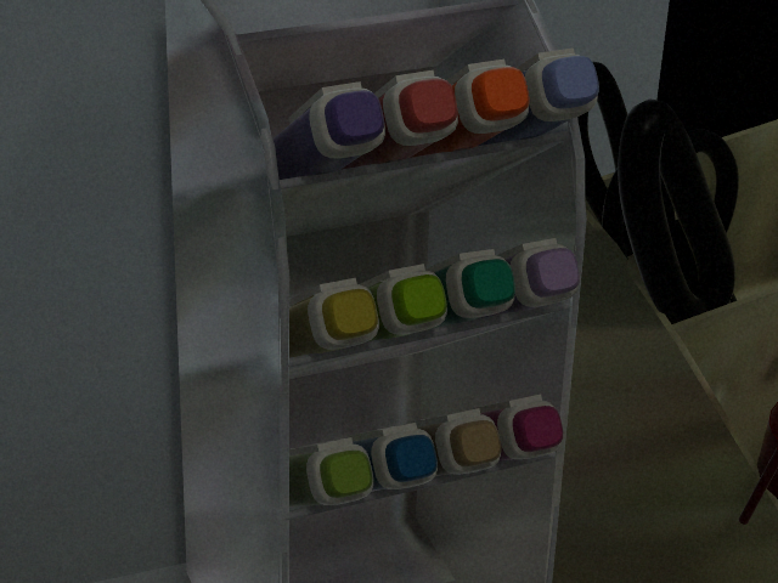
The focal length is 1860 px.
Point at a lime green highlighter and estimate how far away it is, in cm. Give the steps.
Pixel: (327, 471)
Endpoints: (322, 442), (334, 505)
Size in the image = sqrt((334 - 322)^2 + (505 - 442)^2) = 64 px
True size: about 1.5 cm
Distance = focal length * true size / size in the image = 1860 * 1.5 / 64 = 43.6 cm
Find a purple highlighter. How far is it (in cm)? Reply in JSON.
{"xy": [326, 139], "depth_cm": 39.1}
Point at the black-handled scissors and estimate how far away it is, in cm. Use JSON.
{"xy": [675, 271], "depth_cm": 47.5}
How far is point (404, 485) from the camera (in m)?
0.450
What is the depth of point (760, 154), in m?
0.552
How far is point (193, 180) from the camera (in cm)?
47.6
